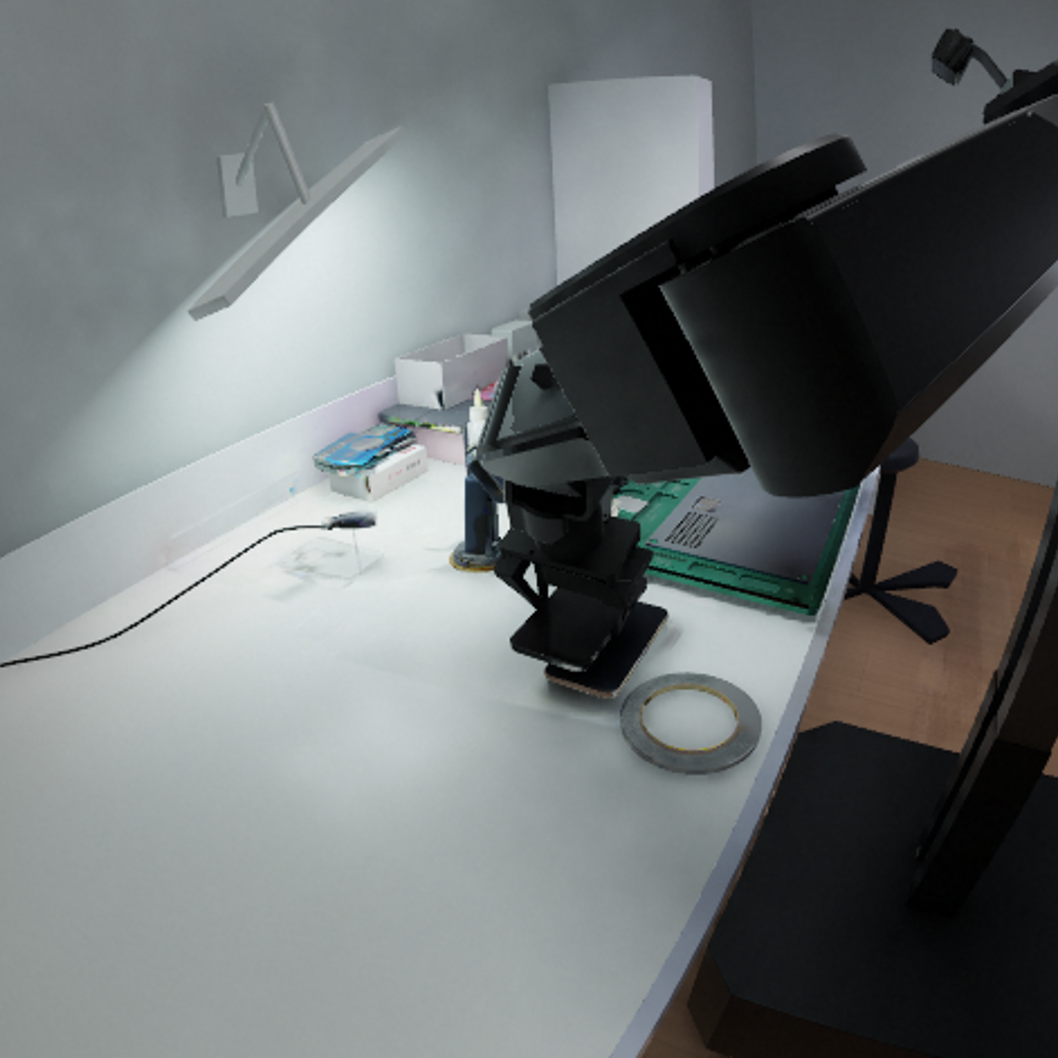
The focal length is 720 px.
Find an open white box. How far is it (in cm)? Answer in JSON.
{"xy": [441, 376], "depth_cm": 106.9}
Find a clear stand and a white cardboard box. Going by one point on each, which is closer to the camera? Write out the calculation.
Clear stand: at (353, 558), depth ≈ 82.5 cm
White cardboard box: at (398, 466), depth ≈ 99.3 cm
Comparison: 82.5 < 99.3
Closer to the camera: clear stand
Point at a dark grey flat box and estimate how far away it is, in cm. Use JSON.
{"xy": [400, 412], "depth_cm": 110.0}
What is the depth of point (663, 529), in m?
0.798
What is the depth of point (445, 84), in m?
1.062
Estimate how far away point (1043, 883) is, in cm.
78.7
